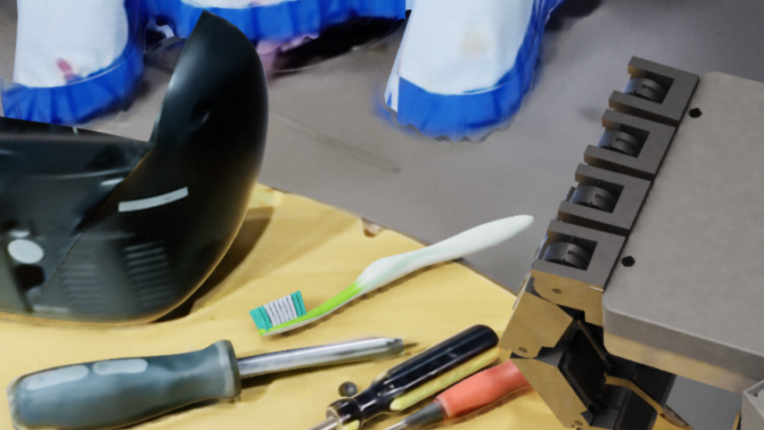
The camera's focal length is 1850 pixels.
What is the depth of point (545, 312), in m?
0.745
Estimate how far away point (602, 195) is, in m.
0.736
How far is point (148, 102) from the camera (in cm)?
232.9
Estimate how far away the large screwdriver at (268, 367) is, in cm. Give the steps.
Real size ~ 20.2 cm
Endpoints: (9, 409), (425, 343)
Size in pixels = sqrt((425 - 9)**2 + (409 - 343)**2) = 421 px
Depth = focal length * real size / size in pixels = 1850 * 20.2 / 421 = 88.8 cm
